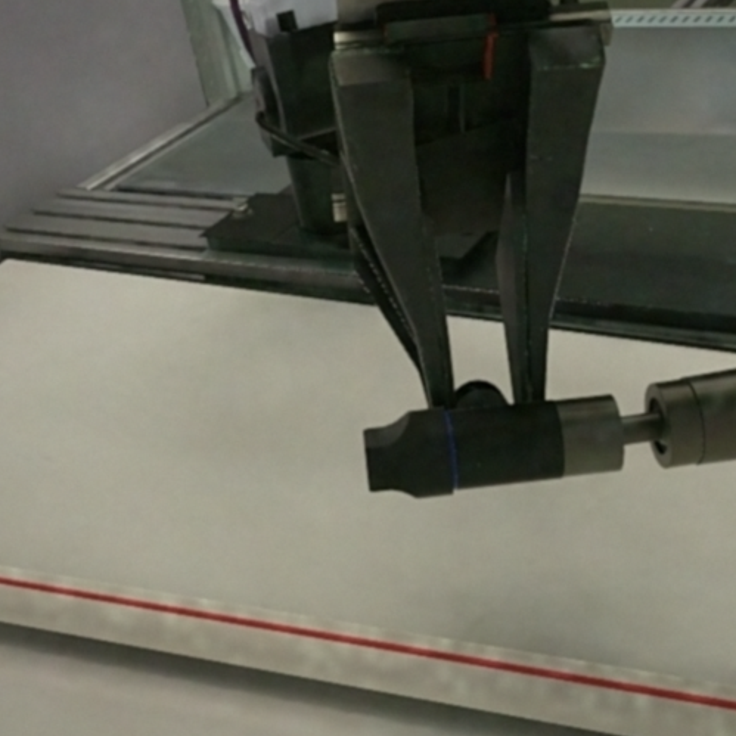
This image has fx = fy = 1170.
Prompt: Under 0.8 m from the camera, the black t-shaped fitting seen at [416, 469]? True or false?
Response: True.

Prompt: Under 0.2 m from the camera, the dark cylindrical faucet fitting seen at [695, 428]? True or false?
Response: False.

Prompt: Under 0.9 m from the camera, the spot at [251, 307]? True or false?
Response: True.

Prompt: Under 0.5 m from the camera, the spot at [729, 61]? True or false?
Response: False.

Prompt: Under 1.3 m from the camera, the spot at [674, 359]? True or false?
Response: True.

